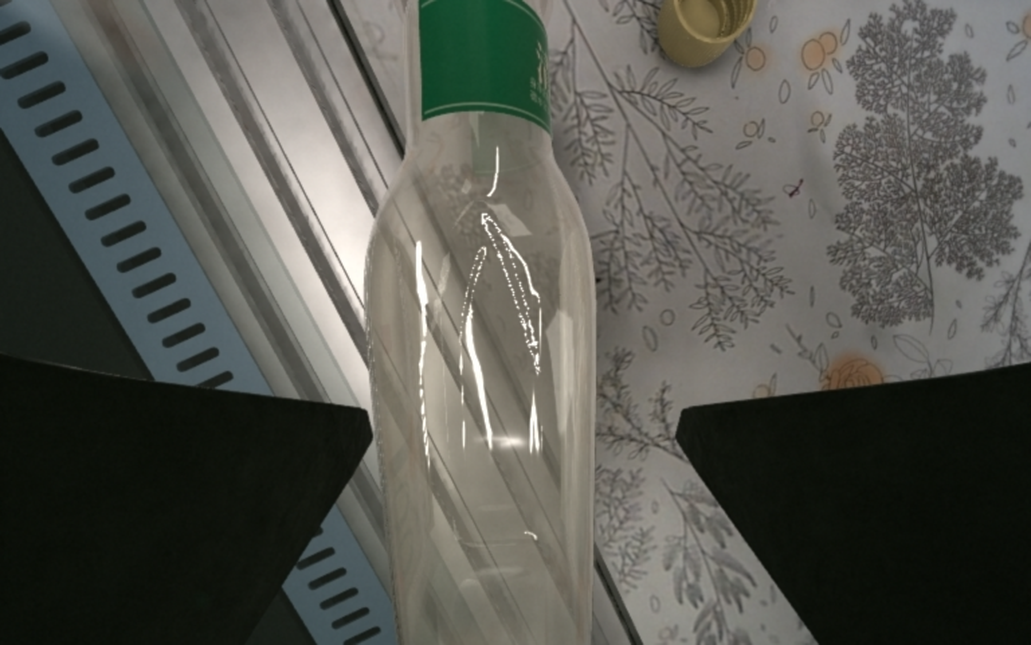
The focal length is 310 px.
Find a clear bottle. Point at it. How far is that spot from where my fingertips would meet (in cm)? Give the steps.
Where the fingertips would meet: at (522, 402), depth ~ 9.1 cm
Clear bottle: at (494, 183), depth ~ 6.5 cm
Forward = object depth - fingertip depth = 6.5 - 9.1 = -2.6 cm
Right of the fingertips ~ -0.6 cm
Down from the fingertips ~ -5.2 cm
Total distance = sqrt(forward**2 + right**2 + down**2) = sqrt((-2.6)**2 + (-0.6)**2 + (-5.2)**2) = 5.8 cm
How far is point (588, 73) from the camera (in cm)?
12.2
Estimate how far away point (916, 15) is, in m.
0.127
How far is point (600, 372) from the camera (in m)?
0.133
